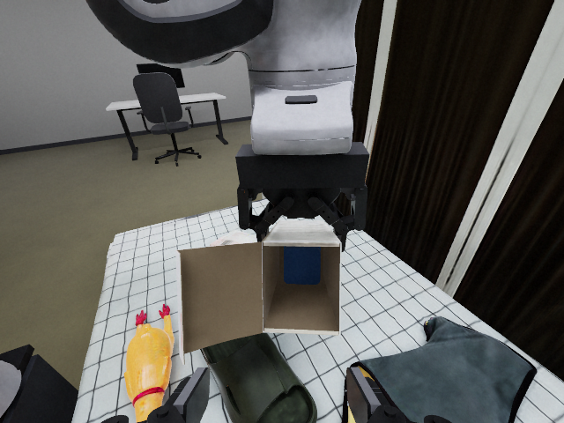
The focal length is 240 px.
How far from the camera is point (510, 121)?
0.49 metres

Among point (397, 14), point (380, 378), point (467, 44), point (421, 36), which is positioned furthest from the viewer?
point (397, 14)

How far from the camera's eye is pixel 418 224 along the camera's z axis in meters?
0.81

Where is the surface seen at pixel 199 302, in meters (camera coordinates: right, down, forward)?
(-0.078, 0.087, 0.227)

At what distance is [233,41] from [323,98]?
6.6 cm

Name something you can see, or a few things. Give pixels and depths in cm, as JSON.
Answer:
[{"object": "orange rubber chicken", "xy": [142, 362], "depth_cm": 36.6}, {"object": "white lamp box", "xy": [248, 277], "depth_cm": 24.6}]

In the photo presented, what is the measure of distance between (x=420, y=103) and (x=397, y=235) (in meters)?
0.46

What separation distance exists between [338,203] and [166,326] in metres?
0.87

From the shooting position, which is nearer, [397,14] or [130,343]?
[130,343]

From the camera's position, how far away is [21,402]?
0.39 metres

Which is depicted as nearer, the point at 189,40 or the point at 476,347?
the point at 189,40

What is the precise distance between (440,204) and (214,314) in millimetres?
731

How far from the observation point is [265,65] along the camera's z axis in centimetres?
16.9

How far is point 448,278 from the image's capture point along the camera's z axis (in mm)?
731

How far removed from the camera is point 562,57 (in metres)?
0.41

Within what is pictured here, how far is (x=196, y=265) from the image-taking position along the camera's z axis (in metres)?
0.22

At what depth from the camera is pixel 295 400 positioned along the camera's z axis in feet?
1.18

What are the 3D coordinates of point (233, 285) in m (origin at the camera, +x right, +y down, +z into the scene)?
(-0.048, 0.075, 0.242)
